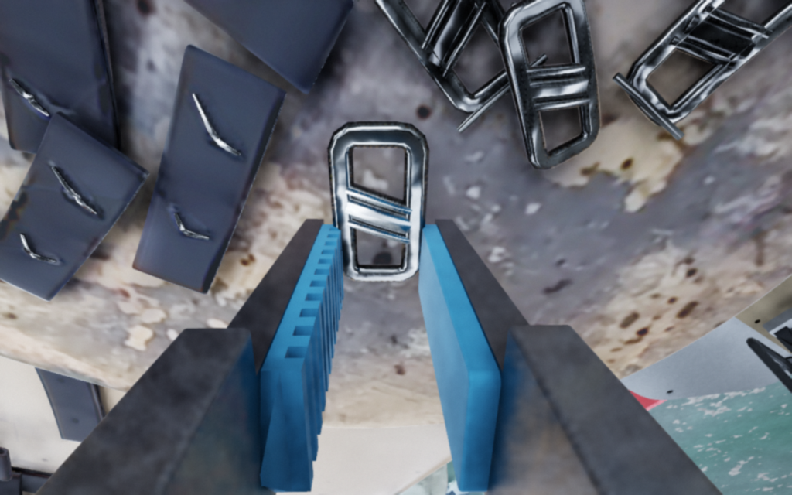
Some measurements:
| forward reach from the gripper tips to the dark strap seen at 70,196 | 1.5 centimeters. |
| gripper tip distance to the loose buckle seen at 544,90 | 4.8 centimeters. |
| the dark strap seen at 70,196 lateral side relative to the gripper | Left. |
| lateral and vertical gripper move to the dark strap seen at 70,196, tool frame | 7.1 centimeters to the left, then 1.0 centimeters up. |
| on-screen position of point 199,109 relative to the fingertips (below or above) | Above. |
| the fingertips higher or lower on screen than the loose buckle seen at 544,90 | Lower. |
